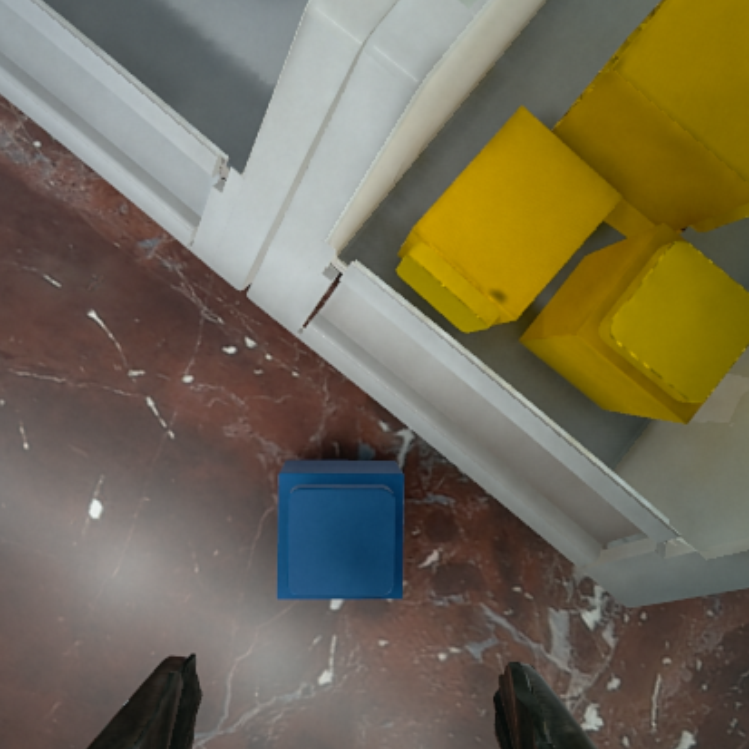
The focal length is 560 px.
Operator: How far does pixel (287, 635) sit to either side of the jaws? Answer in a sentence.
Robot: The TCP must translate sideways to align with pixel (287, 635), by 1.9 cm left.
Operator: Based on the wrist camera image, which vertical direction must the end effector shift to point directly at the yellow toy brick near (483, 282)? Answer in a sentence.
Robot: Per the wrist feed, pointing the jaws at the yellow toy brick near (483, 282) needs a move up.
Operator: Vertical offset of pixel (363, 419) w.r.t. gripper axis, end-effector frame. Answer in a sentence.
Robot: In the gripper frame, the vertical correction needed to align with pixel (363, 419) is 0.6 cm up.
Operator: Would the gripper have to move left or right to meet the yellow toy brick near (483, 282)? Answer in a sentence.
Robot: For alignment with the yellow toy brick near (483, 282), the direction of travel is right.
Operator: Work out how far the gripper fingertips are from the blue toy brick near (334, 554). Answer in a sentence.
Robot: The gap between the jaw tips and the blue toy brick near (334, 554) is about 4.6 cm.
Operator: How far to go forward till I'm level with the yellow toy brick near (483, 282)? Answer in a sentence.
Robot: The yellow toy brick near (483, 282) lies ahead of the gripper tips, along the gripper axis, by 6.2 cm.
